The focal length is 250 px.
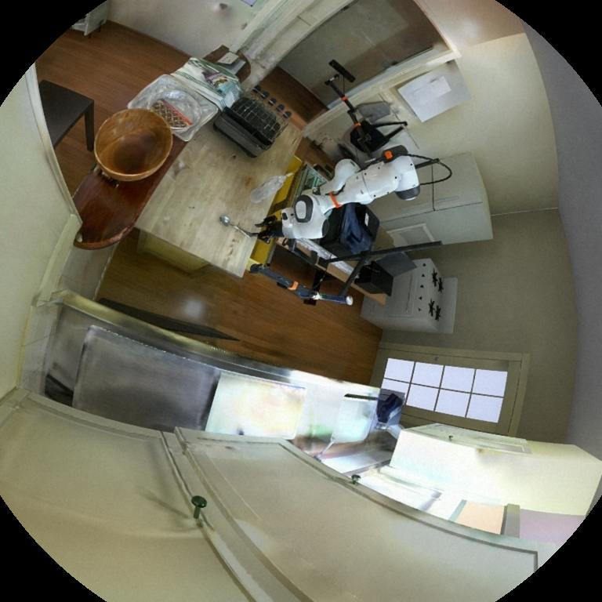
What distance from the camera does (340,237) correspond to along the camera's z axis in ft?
4.17

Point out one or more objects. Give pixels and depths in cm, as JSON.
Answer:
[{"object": "plate rack", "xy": [259, 153], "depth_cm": 107.0}, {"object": "large wooden bowl", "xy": [122, 154], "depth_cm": 60.2}, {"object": "clear pump bottle", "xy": [258, 193], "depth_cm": 107.1}]

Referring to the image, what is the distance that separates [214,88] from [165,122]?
437 mm

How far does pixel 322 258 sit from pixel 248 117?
937 millimetres

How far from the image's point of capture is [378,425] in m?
1.81

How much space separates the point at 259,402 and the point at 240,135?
1.25m

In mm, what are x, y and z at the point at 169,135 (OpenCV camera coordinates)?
(-449, -564, 628)

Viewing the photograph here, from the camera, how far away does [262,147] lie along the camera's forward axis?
1.03 meters

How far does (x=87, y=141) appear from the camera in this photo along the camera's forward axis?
1.06 m

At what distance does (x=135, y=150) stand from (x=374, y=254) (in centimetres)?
113.2

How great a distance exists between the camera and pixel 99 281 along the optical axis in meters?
1.29

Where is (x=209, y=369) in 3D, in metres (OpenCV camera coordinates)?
(-0.299, 0.224, 0.749)

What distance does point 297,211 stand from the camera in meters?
0.90

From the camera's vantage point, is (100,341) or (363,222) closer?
(100,341)

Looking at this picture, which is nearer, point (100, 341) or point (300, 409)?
point (100, 341)

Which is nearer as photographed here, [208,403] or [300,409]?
[208,403]

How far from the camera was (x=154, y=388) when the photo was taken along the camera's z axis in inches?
24.85

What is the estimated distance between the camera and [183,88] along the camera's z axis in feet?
2.19
